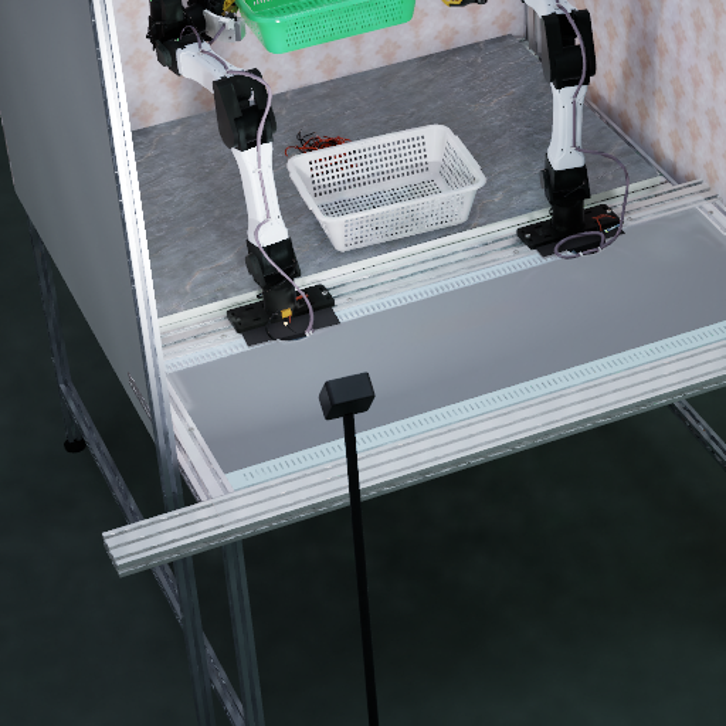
* **point-to-point distance the white plastic basket at 443,133–the surface at 250,311:** 0.62m.
* **spatial distance the surface at 209,295 to the surface at 332,650:** 0.82m.
* **the white plastic basket at 443,133 depth (from camera):** 4.48m.
* **the surface at 209,295 camera distance:** 4.23m.
* **nearer the camera, the surface at 250,311 or the surface at 688,461:** The surface at 250,311.
* **the surface at 706,487 depth estimate:** 4.89m.
